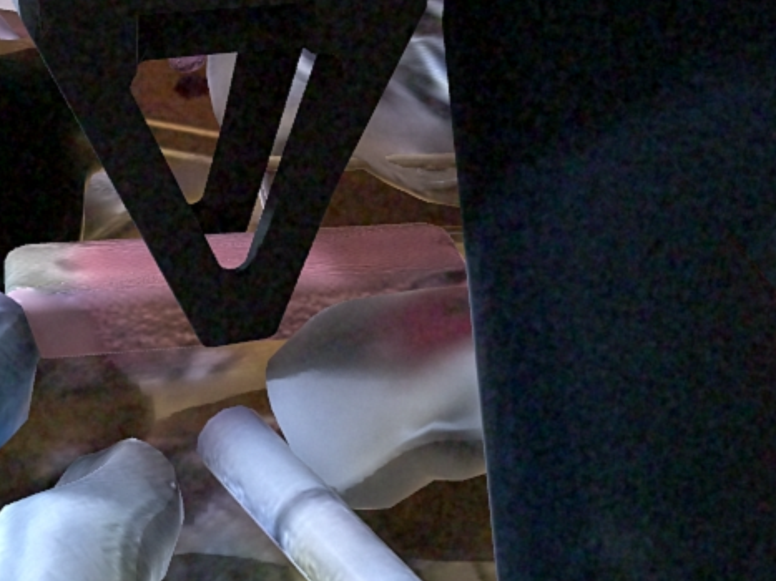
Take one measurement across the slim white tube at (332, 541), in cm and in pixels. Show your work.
Actual size ≈ 1.4 cm
Edge pixels: (301, 572), (358, 516)
Size in pixels = √((358 − 301)² + (572 − 516)²) = 80 px
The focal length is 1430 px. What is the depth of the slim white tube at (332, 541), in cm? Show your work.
Distance = focal length × actual size / size in pixels = 1430 × 1.4 / 80 = 25.0 cm
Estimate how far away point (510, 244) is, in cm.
22.9
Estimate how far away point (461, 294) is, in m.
0.27
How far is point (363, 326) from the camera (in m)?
0.27
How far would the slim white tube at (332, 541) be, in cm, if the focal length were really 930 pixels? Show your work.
Distance = focal length × actual size / size in pixels = 930 × 1.4 / 80 = 16.3 cm
